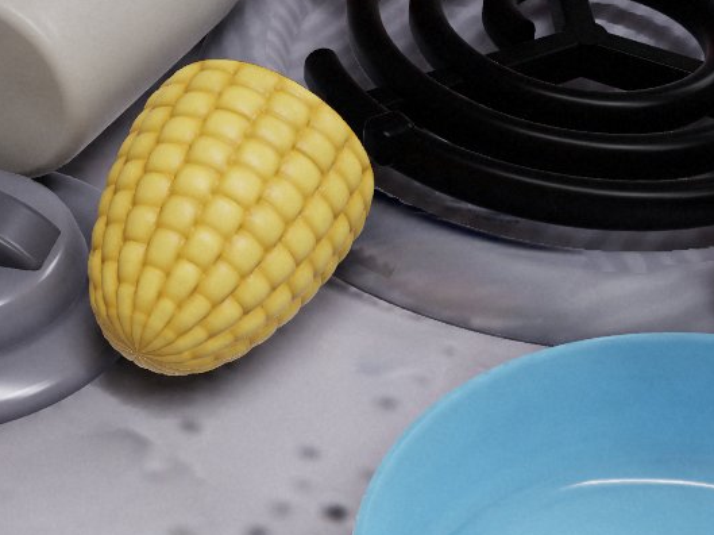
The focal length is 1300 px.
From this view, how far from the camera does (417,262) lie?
0.630ft

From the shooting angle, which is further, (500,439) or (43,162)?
(43,162)

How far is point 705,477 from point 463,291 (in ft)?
0.147

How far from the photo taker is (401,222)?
19.5 cm

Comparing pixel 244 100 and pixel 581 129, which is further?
pixel 581 129

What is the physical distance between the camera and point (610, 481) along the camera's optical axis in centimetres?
16.2

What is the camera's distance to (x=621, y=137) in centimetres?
20.0

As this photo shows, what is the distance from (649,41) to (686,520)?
11.7 centimetres

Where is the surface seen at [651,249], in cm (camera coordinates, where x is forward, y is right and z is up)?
(20.1, 4.6, 0.3)

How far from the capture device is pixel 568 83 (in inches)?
9.30

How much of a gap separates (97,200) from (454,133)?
5.7cm

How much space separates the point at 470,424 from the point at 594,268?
48 mm

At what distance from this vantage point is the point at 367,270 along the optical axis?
194 mm

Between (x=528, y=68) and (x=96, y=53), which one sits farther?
(x=528, y=68)

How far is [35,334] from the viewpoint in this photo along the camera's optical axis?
0.179 metres

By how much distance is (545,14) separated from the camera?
0.834 feet

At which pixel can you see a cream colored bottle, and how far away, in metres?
(11,39), 0.185 metres

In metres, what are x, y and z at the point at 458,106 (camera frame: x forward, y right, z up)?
(0.206, 0.016, 0.026)
